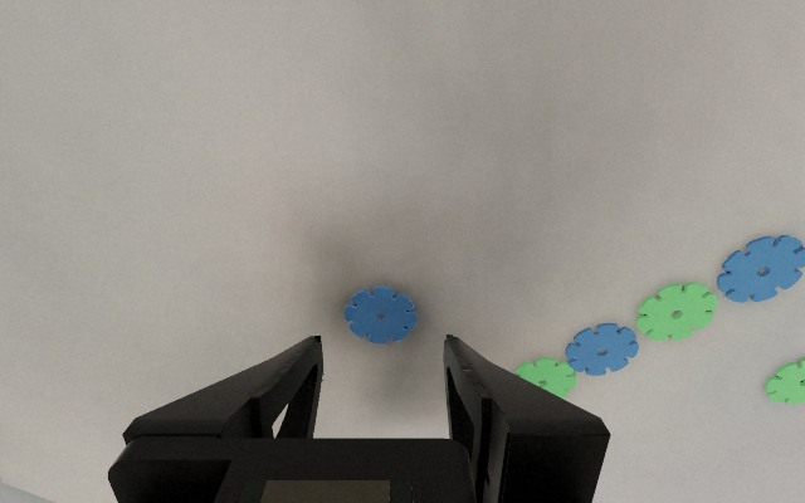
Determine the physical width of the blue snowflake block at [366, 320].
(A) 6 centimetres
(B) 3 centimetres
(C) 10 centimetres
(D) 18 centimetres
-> (B)
